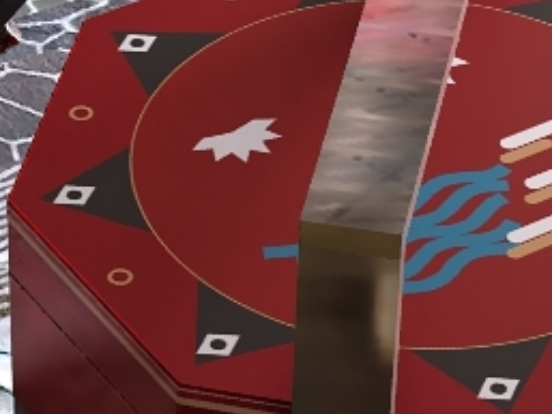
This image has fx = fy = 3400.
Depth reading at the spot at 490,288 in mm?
1092
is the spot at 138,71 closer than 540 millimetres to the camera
no
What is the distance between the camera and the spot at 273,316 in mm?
1079
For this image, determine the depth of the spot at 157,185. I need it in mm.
1130
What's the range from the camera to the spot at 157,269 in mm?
1096
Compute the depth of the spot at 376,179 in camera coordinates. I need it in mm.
1007
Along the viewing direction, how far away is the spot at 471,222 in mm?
1119
